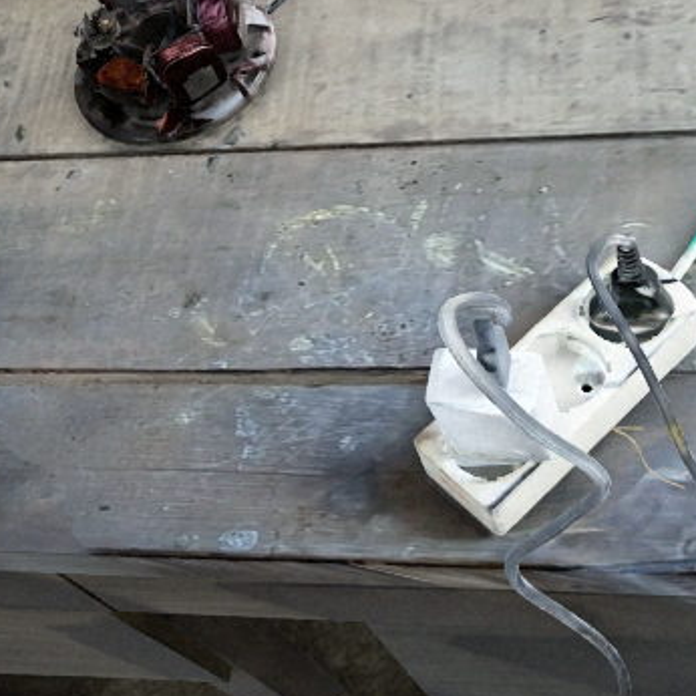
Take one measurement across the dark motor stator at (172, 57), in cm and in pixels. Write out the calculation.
Physical span: about 10.9 cm
Endpoints: (76, 57), (275, 57)
Span in pixels = 275 - 76 = 199 px
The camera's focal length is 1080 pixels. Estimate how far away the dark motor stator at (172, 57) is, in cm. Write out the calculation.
Depth = focal length * physical span / span in pixels = 1080 * 10.9 / 199 = 59.2 cm
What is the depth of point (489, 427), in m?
0.415
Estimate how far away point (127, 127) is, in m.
0.601
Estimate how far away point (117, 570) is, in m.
0.502
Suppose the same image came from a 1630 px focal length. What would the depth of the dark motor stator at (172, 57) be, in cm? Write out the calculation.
Depth = focal length * physical span / span in pixels = 1630 * 10.9 / 199 = 89.3 cm
